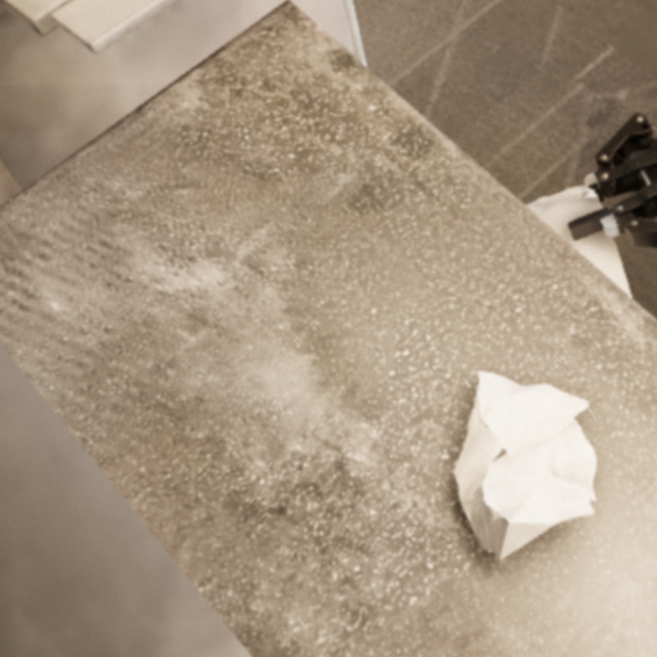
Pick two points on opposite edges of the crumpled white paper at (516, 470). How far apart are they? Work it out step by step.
True size ~ 8.6 cm
Opposite edges: (459, 459), (591, 486)
Size in pixels = sqrt((591 - 459)**2 + (486 - 459)**2) = 135 px
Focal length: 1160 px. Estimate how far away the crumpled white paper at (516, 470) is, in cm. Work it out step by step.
Distance from the camera = focal length * true size / size in pixels = 1160 * 8.6 / 135 = 73.9 cm
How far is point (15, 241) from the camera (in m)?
0.86
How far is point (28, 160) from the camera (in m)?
1.36
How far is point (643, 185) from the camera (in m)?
0.99
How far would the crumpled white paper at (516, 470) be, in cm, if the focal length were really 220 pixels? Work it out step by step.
Distance from the camera = focal length * true size / size in pixels = 220 * 8.6 / 135 = 14.0 cm
